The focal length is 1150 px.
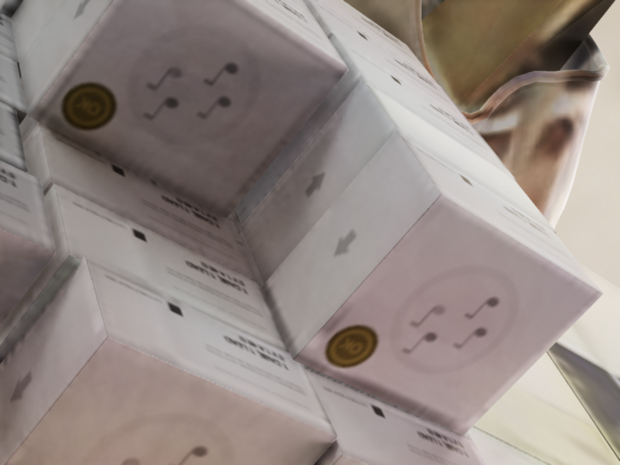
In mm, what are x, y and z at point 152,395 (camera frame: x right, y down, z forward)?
(-52, 53, 378)

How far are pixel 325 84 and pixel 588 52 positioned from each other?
40.5cm

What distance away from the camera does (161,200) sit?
48.5 centimetres

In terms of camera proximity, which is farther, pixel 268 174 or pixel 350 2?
pixel 350 2

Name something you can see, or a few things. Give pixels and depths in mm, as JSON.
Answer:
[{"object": "box", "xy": [66, 171], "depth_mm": 444}]

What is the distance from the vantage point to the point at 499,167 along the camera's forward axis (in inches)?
21.53

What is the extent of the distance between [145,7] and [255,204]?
0.112 meters

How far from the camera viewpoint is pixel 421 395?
0.479 meters

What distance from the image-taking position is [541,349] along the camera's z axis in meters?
0.485

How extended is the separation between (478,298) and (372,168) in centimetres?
6.7

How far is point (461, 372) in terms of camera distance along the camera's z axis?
47.8 centimetres

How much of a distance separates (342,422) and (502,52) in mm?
424

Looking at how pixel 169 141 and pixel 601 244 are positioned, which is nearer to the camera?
pixel 169 141

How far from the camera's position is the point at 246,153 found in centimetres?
49.9

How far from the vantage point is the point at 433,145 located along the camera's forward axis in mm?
482

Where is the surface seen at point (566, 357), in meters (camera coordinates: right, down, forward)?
(0.239, 0.116, 1.073)

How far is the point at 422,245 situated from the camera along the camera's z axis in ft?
1.413
